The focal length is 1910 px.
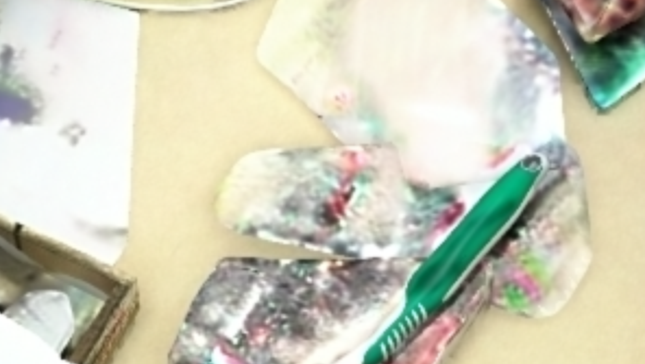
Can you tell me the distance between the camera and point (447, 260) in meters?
0.981

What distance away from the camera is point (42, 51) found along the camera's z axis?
3.651 feet

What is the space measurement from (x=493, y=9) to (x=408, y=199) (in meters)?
0.115

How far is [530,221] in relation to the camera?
1043 millimetres

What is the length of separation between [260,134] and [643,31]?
0.232 meters

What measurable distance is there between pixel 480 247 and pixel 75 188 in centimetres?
23.3

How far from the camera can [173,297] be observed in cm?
102.5

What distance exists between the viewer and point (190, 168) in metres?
1.071

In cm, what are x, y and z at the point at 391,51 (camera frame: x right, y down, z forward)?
(3.9, -7.4, 108.3)

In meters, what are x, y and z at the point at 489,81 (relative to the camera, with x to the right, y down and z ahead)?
(0.091, -0.055, 1.047)

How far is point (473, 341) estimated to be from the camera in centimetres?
101.1

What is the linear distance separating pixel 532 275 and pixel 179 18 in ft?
0.880

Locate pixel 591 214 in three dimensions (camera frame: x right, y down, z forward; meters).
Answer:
(0.149, 0.018, 1.055)

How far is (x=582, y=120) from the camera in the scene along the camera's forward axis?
109.0 cm

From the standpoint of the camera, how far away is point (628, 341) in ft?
3.316

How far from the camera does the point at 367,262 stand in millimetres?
1009
